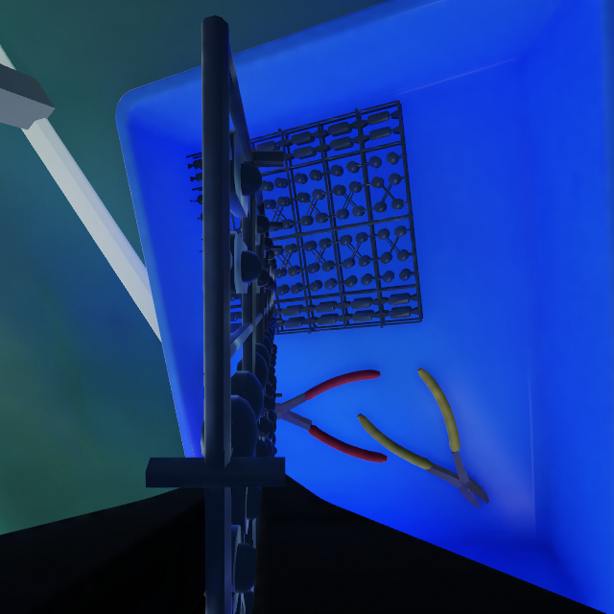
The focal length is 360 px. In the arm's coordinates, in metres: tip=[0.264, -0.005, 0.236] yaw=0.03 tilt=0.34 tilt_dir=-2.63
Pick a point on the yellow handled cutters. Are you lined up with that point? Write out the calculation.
Yellow handled cutters: at (452, 429)
Spot straight below the gripper: (370, 294)
Gap right in the picture ≈ 0.075 m
Gap up in the picture ≈ -0.112 m
Picture right, in the arm's axes = (cos(yaw), sin(yaw)) = (cos(0.03), sin(0.03)) = (1.000, 0.030)
Picture up, in the arm's axes = (-sin(yaw), cos(yaw)) = (-0.030, 1.000)
Move = gap right · picture right + gap up · picture up = 0.075 · (1.000, 0.030) + (-0.112) · (-0.030, 1.000) = (0.078, -0.110) m
Target = tip + move = (0.264, -0.005) + (0.078, -0.110) = (0.342, -0.115) m
Length of the move = √(0.078² + (-0.110)²) = 0.135 m
Lined up (within 0.02 m)? 0.135 ≥ 0.02, so no
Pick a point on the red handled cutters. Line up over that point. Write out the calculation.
Red handled cutters: at (346, 448)
Spot straight below the gripper: (370, 294)
Gap right in the picture ≈ -0.014 m
Gap up in the picture ≈ -0.147 m
Picture right, in the arm's axes = (cos(yaw), sin(yaw)) = (cos(0.03), sin(0.03)) = (1.000, 0.030)
Picture up, in the arm's axes = (-sin(yaw), cos(yaw)) = (-0.030, 1.000)
Move = gap right · picture right + gap up · picture up = -0.014 · (1.000, 0.030) + (-0.147) · (-0.030, 1.000) = (-0.010, -0.147) m
Target = tip + move = (0.264, -0.005) + (-0.010, -0.147) = (0.254, -0.152) m
Length of the move = √((-0.010)² + (-0.147)²) = 0.147 m
Lined up before moving (within 0.02 m)? 0.147 ≥ 0.02, so no
